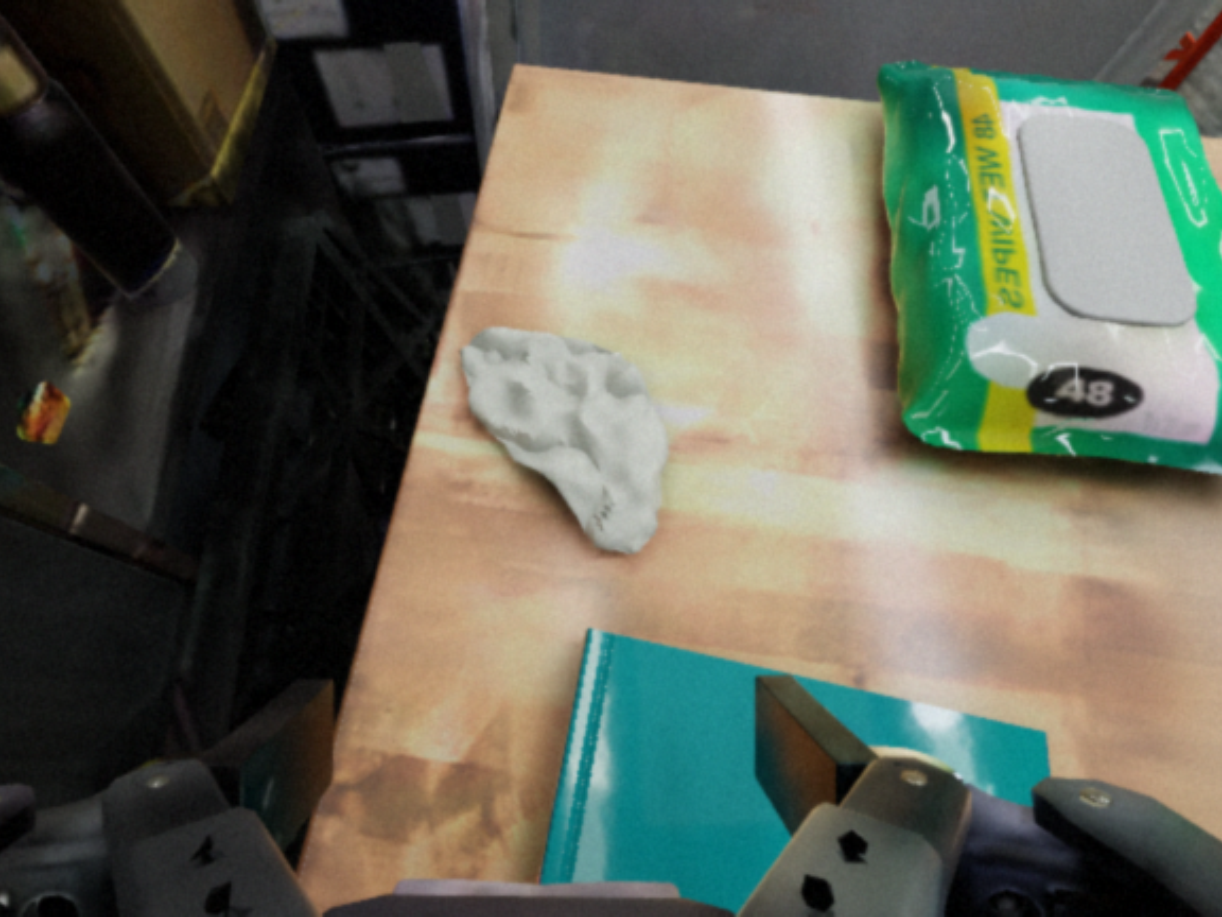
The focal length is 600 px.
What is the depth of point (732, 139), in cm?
35.2
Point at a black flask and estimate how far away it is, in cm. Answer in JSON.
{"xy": [68, 177], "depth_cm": 45.4}
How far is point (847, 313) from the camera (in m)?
0.303
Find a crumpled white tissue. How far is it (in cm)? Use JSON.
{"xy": [584, 431], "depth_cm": 26.1}
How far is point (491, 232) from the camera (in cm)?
32.2
